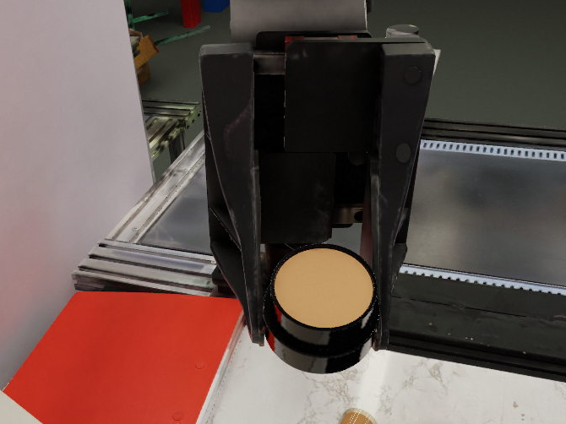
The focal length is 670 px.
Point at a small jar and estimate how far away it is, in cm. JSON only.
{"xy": [334, 299], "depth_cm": 25.1}
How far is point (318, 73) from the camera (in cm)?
28.7
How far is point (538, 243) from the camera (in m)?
0.915
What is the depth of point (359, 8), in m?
0.286
